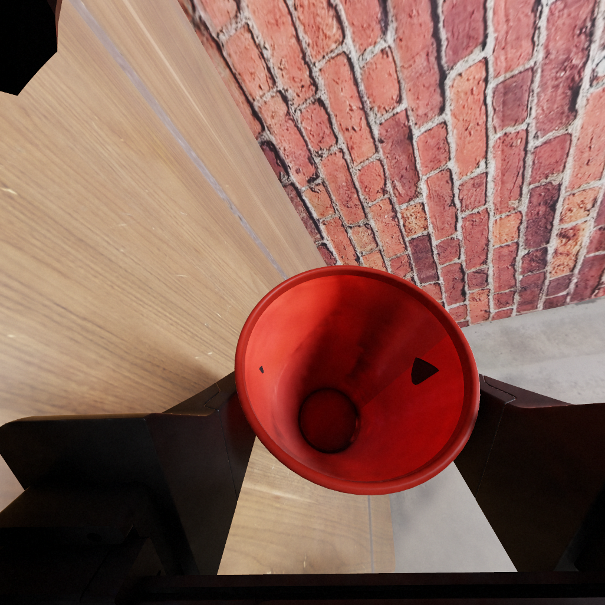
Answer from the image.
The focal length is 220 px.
Operator: Give an estimate of the distance between the point at (114,95) and the red cup at (346,384).
Robot: Somewhere around 388 mm.
Operator: Estimate the true distance between the point at (264,459) and the point at (114,243).
Robot: The distance is about 303 mm.
Operator: How far do you reckon the point at (173,122) is from the point at (88,310)?
Robot: Just about 294 mm.
Operator: I need the actual distance from the point at (62,184) to the point at (46,342), not the on-screen one.
Robot: Close to 133 mm.
Operator: Could you estimate how far the red cup at (346,384) is from the camera?
Robot: It's roughly 173 mm from the lens.
